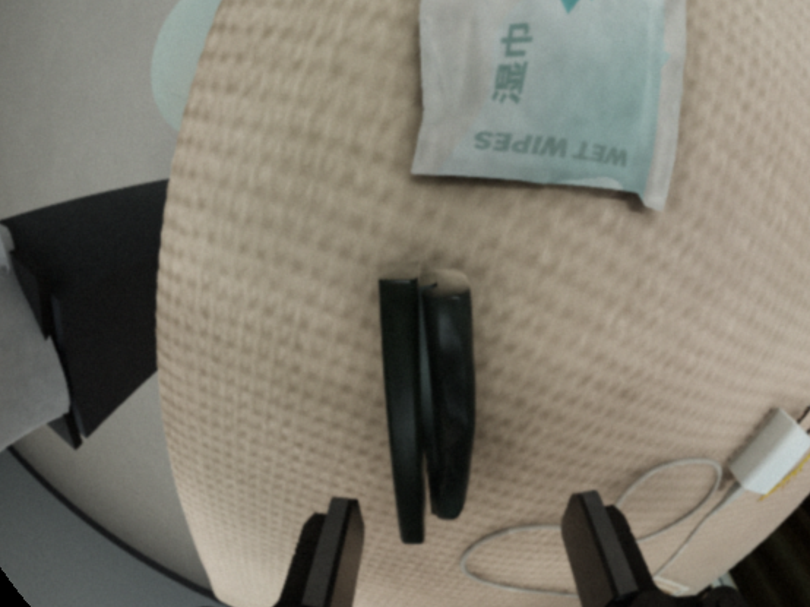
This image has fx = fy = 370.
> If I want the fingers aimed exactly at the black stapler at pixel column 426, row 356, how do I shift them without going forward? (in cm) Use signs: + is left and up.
1.2, 3.8
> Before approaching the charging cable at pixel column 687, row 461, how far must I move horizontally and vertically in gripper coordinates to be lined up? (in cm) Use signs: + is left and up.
-13.7, -5.8
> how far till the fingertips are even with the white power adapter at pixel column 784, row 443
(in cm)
3.2
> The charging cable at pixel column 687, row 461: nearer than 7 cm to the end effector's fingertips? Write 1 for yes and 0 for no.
0
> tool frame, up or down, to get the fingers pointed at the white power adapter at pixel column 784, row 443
down
